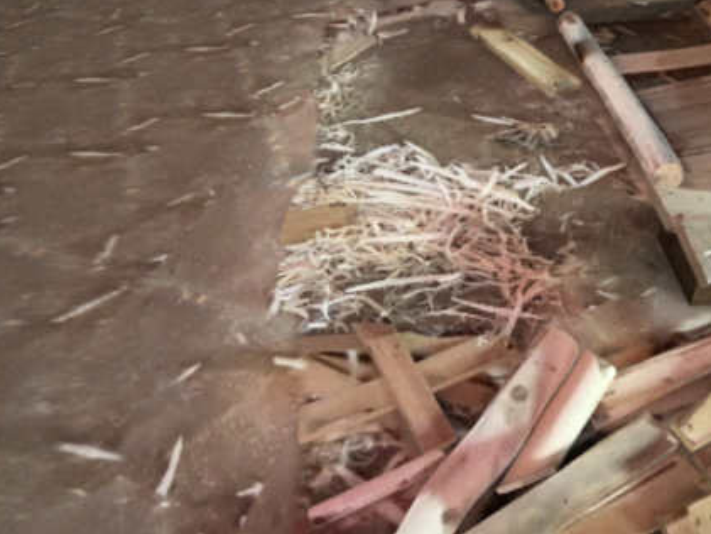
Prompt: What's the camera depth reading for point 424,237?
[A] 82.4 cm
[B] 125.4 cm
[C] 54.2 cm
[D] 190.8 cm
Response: A

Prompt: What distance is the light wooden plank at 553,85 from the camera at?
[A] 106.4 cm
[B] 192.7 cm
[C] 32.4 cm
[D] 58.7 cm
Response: A

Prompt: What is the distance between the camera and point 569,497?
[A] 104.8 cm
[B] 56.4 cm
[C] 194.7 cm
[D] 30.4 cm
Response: B

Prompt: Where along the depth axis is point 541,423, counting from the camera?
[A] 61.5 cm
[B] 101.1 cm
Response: A

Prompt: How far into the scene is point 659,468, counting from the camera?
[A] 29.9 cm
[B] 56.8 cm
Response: B

